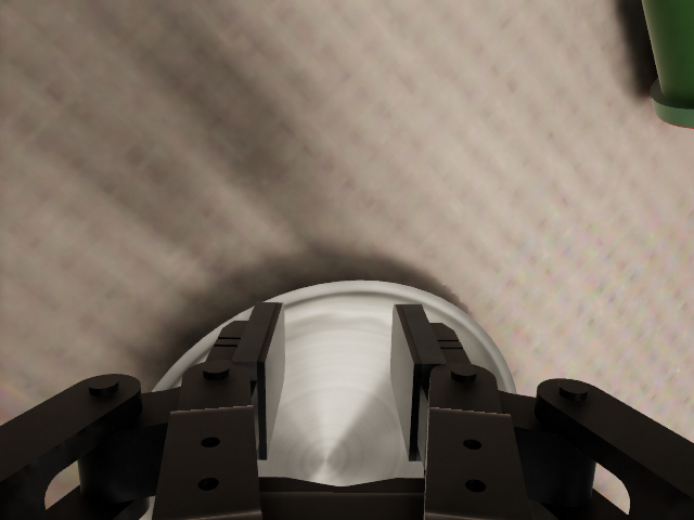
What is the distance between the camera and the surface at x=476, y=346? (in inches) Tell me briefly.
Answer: The camera is 8 inches from the surface at x=476, y=346.
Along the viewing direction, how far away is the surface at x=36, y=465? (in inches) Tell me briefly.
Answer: That's 3 inches.
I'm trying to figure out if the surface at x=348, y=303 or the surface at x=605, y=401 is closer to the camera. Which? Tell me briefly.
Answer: Should be the surface at x=605, y=401.
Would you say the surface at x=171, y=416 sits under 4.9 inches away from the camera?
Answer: Yep
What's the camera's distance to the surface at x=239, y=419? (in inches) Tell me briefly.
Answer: That's 3 inches.
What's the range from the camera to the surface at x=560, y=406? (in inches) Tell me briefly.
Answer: I'd estimate 4 inches.
